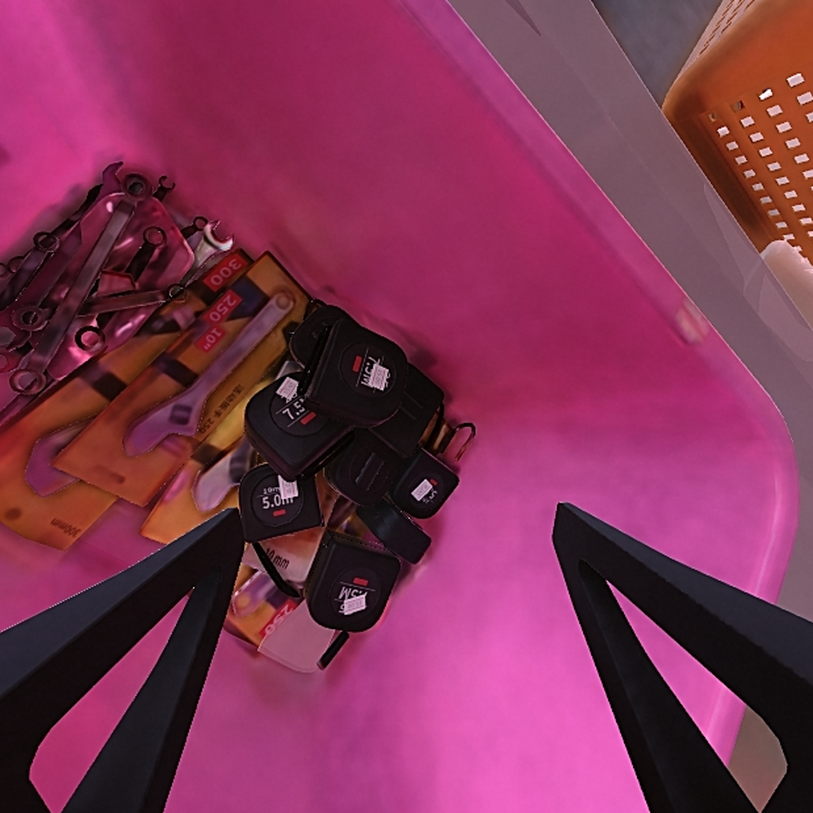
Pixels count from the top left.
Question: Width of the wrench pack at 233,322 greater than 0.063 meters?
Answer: Yes

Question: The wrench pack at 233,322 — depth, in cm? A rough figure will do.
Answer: Close to 36 centimeters.

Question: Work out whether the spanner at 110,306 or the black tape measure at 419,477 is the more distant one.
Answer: The more distant is the black tape measure.

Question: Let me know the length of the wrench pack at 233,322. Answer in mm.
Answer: I'd say 256 millimeters.

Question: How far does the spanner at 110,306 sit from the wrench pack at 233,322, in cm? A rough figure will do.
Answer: Roughly 10 centimeters in a straight line.

